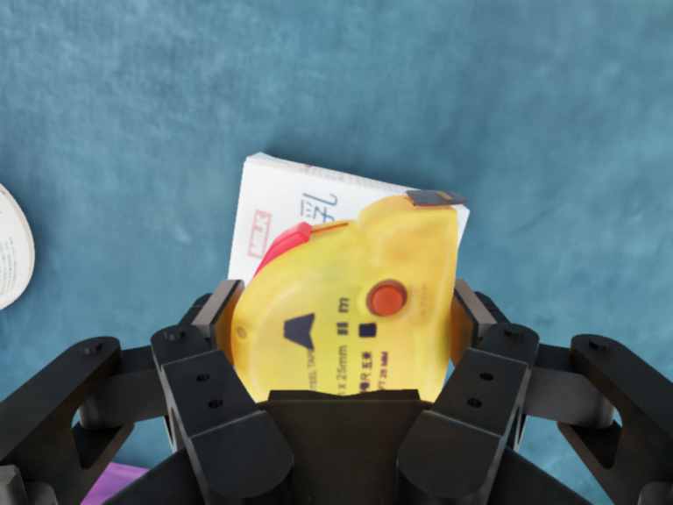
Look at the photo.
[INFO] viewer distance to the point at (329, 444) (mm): 73
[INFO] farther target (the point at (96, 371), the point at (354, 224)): point at (354, 224)
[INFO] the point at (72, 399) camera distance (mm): 86
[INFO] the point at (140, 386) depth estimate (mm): 103
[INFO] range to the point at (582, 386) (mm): 99
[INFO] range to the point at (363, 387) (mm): 125
